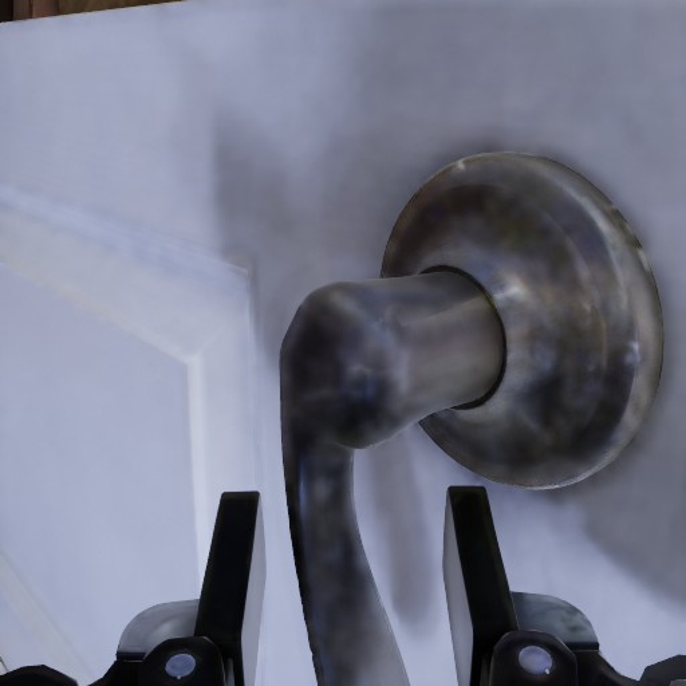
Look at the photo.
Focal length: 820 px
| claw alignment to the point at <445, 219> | right 1.8 cm and up 5.3 cm |
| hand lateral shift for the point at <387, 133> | right 0.8 cm |
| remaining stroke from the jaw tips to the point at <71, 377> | 20.4 cm |
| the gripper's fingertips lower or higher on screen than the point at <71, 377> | lower |
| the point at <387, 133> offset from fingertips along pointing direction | 5.5 cm |
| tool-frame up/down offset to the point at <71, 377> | down 8.1 cm |
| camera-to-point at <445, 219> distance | 16.1 cm |
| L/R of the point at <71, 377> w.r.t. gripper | left |
